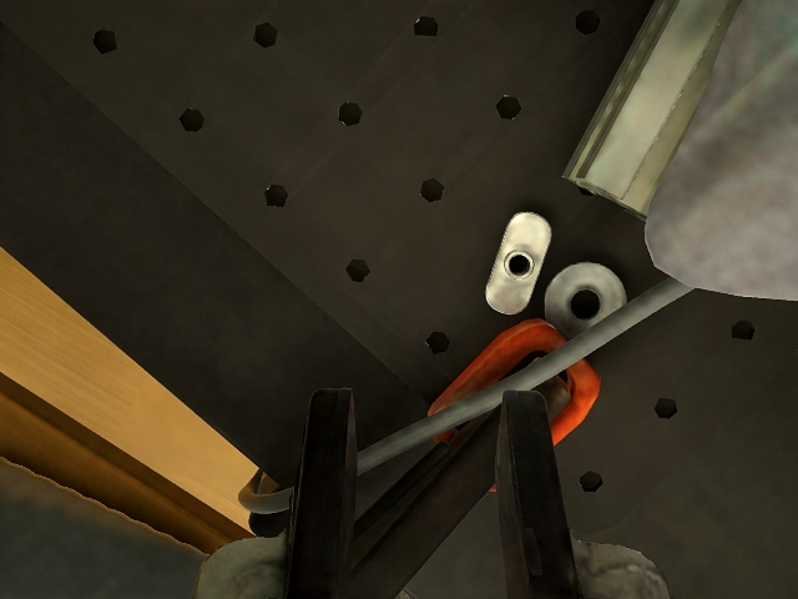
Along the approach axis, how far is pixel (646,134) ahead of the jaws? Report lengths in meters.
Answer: 0.058 meters
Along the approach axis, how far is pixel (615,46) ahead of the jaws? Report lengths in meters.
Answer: 0.089 meters
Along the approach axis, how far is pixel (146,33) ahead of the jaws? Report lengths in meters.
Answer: 0.091 meters
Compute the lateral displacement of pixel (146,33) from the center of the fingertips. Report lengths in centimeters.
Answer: left by 6.1 centimeters
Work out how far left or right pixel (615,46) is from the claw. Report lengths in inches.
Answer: right by 1.7 inches
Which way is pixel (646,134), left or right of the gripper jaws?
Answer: right
